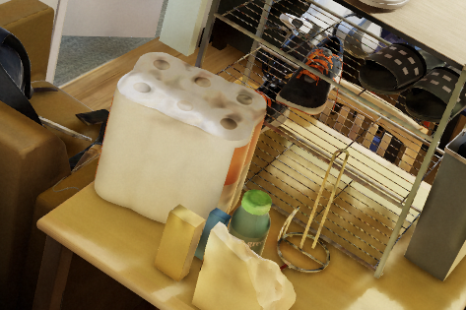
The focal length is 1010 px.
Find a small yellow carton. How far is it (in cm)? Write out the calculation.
Location: (168, 258)
Edges: (161, 237), (195, 248)
Span in the image = sqrt((195 - 161)**2 + (248 - 237)**2) = 36 px
Physical span ~ 7.8 cm
Depth = focal length * physical span / span in the image = 1010 * 7.8 / 36 = 218.8 cm
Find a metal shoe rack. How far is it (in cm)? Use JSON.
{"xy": [440, 29], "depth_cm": 218.5}
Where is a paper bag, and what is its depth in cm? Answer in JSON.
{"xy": [243, 309], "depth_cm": 207.8}
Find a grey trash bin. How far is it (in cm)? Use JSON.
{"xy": [454, 229], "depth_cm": 236.9}
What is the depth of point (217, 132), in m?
2.185
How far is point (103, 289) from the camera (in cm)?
275.4
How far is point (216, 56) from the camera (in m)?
4.427
